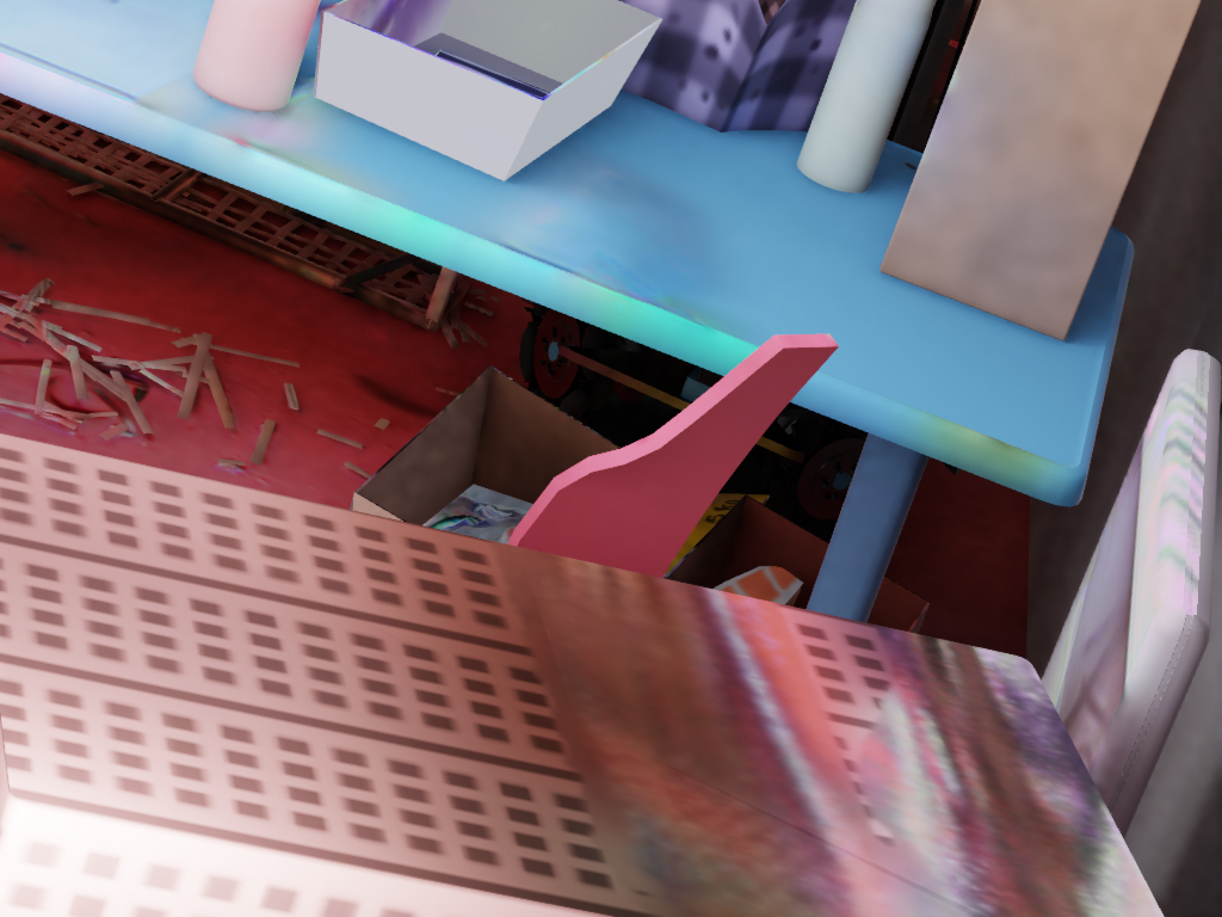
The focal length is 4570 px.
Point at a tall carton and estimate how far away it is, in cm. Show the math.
Location: (1077, 71)
Edges: (944, 99), (1133, 171)
Apparent span = √((1133 − 944)² + (171 − 99)²) = 202 px
True span ≈ 17.1 cm
Distance = focal length × true span / apparent span = 4570 × 17.1 / 202 = 386.9 cm
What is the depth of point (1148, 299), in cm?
448.7
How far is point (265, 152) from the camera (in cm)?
373.0
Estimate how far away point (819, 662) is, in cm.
296.3
